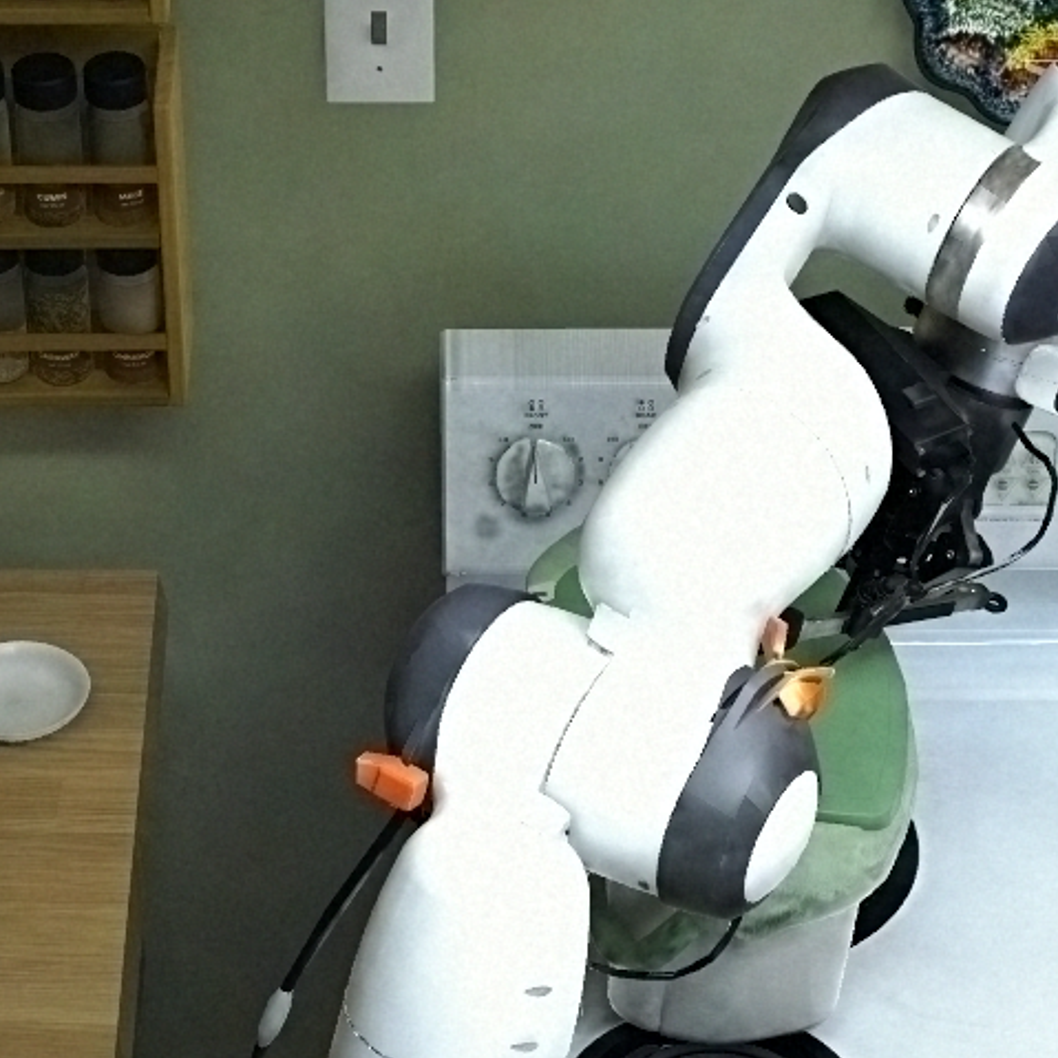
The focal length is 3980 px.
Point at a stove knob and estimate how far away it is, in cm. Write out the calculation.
Position in the image: (537, 491)
Edge pixels: (496, 475), (574, 475)
Apparent size = 574 − 496 = 78 px
Actual size ≈ 5.1 cm
Depth = focal length × actual size / apparent size = 3980 × 5.1 / 78 = 260.2 cm
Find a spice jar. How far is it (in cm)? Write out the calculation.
Position in the image: (135, 144)
Edge pixels: (86, 132), (151, 132)
Apparent size = 151 − 86 = 65 px
Actual size ≈ 4.2 cm
Depth = focal length × actual size / apparent size = 3980 × 4.2 / 65 = 257.2 cm
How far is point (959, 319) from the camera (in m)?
2.095
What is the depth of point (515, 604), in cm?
191.0
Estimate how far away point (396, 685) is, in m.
1.901
